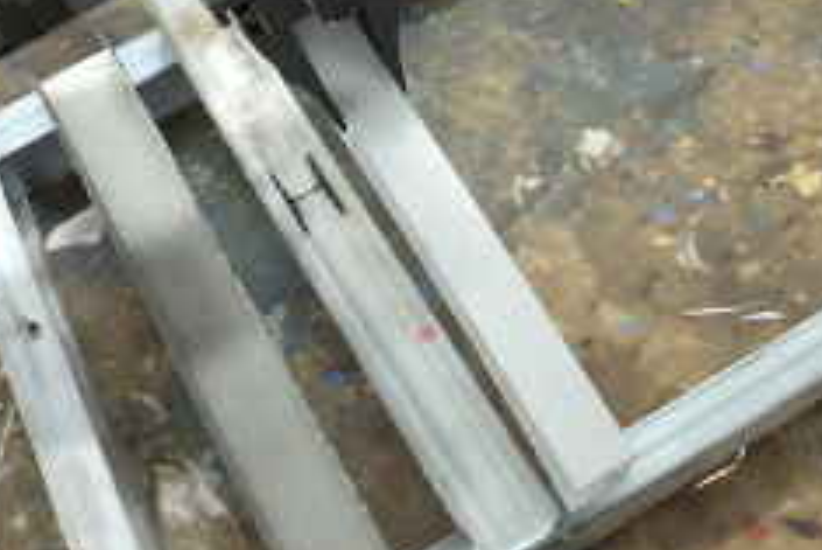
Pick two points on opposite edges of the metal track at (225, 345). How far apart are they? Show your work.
Actual size ≈ 5.8 cm
Edge pixels: (179, 371), (265, 323)
Size in pixels = √((265 - 179)² + (371 - 323)²) = 98 px
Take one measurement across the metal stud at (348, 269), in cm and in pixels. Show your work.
Actual size ≈ 5.0 cm
Edge pixels: (315, 290), (389, 245)
Size in pixels = √((389 - 315)² + (290 - 245)²) = 87 px
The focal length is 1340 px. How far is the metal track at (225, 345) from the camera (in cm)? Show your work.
Distance from the camera = focal length · actual size / size in pixels = 1340 · 5.8 / 98 = 79.3 cm
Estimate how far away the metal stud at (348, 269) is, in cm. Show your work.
Distance from the camera = focal length · actual size / size in pixels = 1340 · 5.0 / 87 = 77.0 cm
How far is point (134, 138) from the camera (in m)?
0.878
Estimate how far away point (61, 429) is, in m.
0.797
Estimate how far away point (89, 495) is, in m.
0.778
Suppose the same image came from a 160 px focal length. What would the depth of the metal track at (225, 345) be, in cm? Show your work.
Distance from the camera = focal length · actual size / size in pixels = 160 · 5.8 / 98 = 9.5 cm
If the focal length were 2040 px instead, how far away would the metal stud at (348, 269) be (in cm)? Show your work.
Distance from the camera = focal length · actual size / size in pixels = 2040 · 5.0 / 87 = 117.2 cm
